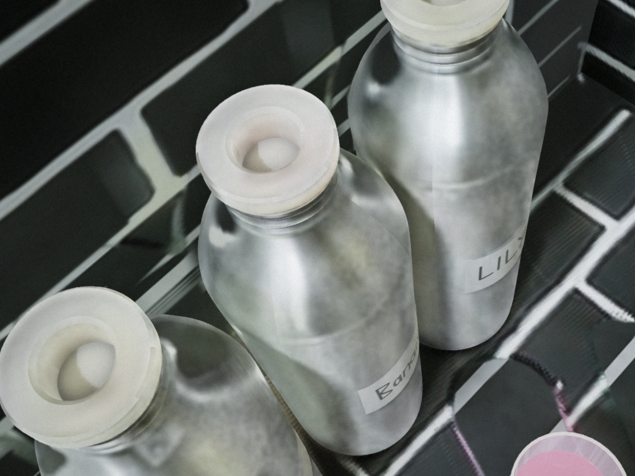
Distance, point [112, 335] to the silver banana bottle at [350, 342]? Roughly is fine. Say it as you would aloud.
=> Eight centimetres
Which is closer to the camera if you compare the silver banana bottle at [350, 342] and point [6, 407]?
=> Point [6, 407]
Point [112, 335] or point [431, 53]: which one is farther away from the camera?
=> Point [431, 53]
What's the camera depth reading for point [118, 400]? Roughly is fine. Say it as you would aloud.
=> Seventeen centimetres
